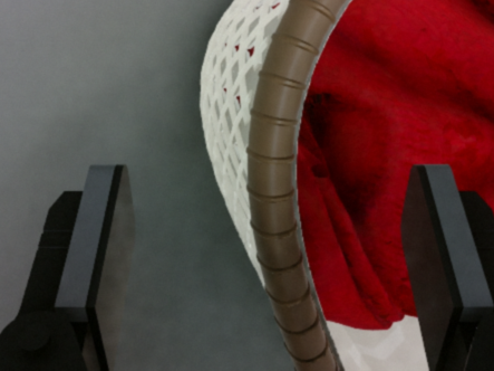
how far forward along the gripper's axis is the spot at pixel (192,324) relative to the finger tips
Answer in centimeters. 8.4 cm
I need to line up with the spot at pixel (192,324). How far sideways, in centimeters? Left by 2.8 cm
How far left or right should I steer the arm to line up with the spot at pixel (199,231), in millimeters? Left by 25 mm
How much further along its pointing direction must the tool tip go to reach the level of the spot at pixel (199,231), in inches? 4.1 in
